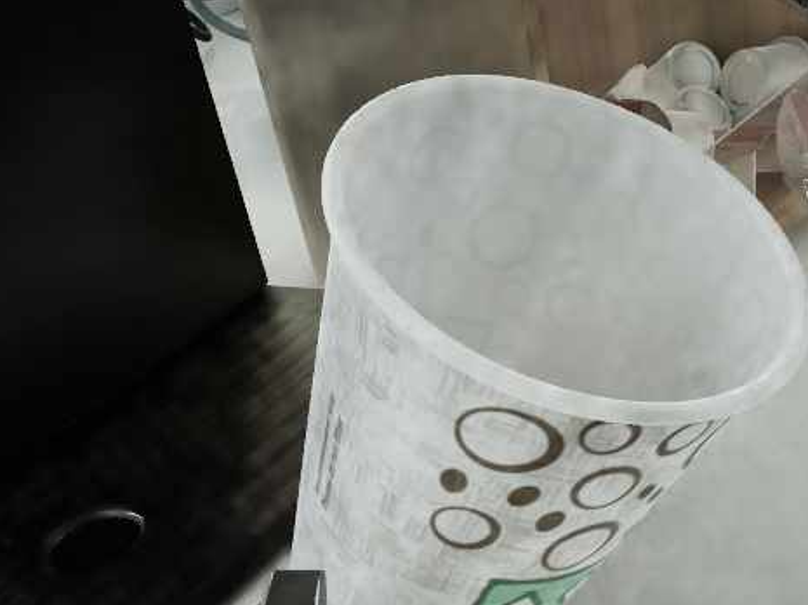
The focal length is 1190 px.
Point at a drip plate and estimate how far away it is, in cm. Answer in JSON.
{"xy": [49, 539], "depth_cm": 31.6}
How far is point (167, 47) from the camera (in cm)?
38.3
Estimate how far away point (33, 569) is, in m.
0.304
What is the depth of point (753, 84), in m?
0.487
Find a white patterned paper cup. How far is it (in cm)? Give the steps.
Location: (534, 256)
Endpoints: (293, 533), (677, 137)
Size in the image = sqrt((677 - 293)^2 + (533 - 137)^2) = 552 px
Physical size: about 11.2 cm
Depth = focal length * physical size / size in the image = 1190 * 11.2 / 552 = 24.1 cm
